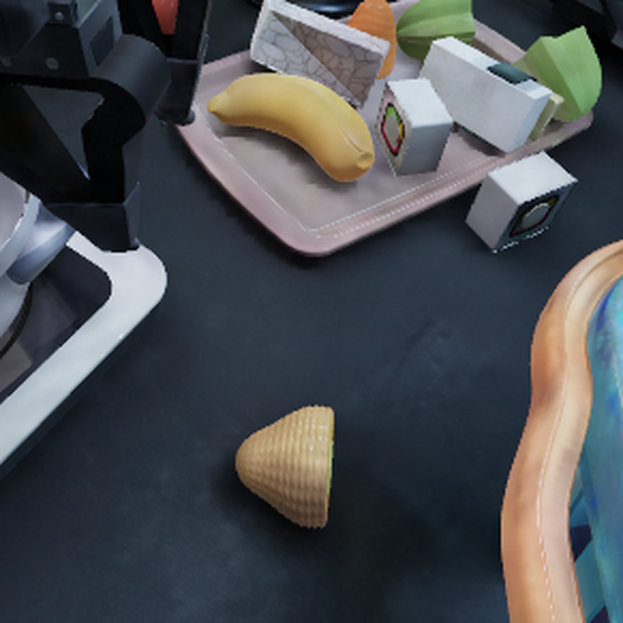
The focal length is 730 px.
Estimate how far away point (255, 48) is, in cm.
42.0
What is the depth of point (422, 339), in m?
0.322
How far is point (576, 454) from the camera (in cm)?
15.7
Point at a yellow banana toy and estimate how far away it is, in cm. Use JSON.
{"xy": [343, 133], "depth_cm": 36.0}
